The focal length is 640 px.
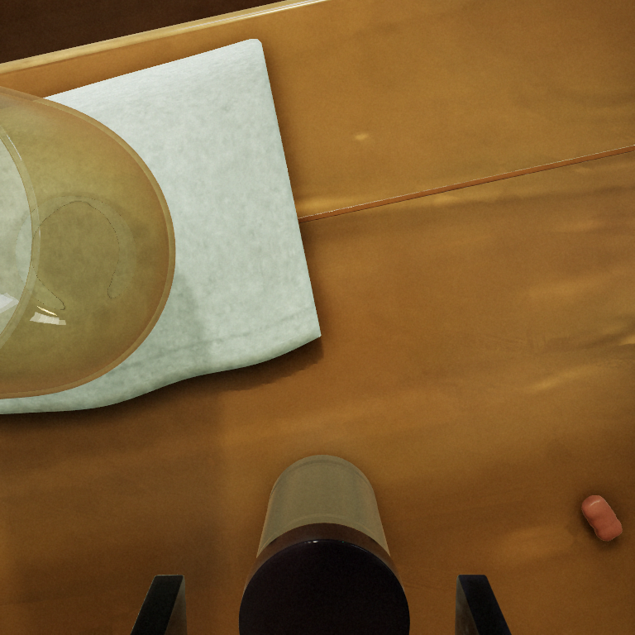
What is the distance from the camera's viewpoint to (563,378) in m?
0.248

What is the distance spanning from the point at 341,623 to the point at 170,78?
0.624 feet

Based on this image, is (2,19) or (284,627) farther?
(2,19)

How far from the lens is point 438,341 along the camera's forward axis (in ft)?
0.811

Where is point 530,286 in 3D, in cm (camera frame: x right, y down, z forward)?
(8.2, -1.2, 24.6)

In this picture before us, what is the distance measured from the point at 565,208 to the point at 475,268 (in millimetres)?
41

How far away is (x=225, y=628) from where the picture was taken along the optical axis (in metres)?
0.253

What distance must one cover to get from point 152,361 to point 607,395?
0.175 m

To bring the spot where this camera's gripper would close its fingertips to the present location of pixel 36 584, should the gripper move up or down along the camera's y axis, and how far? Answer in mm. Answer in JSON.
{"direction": "down", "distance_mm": 34}

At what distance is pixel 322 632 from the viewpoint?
6.39 inches

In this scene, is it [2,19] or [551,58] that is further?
[2,19]

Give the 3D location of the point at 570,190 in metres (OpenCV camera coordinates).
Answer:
(0.097, -0.049, 0.244)

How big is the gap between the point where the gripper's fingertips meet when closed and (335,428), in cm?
8.7

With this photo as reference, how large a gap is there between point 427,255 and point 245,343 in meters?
0.077

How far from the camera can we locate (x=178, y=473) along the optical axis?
250 millimetres

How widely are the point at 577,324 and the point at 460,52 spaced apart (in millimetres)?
113

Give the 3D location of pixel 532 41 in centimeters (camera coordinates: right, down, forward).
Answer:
(8.2, -10.4, 24.1)

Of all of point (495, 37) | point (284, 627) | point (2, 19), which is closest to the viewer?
point (284, 627)

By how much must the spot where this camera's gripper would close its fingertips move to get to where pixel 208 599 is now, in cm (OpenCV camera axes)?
(-4.4, 4.0, 8.5)

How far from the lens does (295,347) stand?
9.40 inches

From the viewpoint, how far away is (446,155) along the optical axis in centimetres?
24.3

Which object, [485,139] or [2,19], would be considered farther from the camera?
[2,19]

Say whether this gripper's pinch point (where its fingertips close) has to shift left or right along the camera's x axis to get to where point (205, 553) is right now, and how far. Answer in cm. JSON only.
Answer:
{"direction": "left", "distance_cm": 4.5}

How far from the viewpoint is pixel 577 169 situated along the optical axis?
0.244 m

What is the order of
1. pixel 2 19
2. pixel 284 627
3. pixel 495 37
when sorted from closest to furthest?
pixel 284 627
pixel 495 37
pixel 2 19

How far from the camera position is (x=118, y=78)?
0.238 metres

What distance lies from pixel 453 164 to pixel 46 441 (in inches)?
7.51
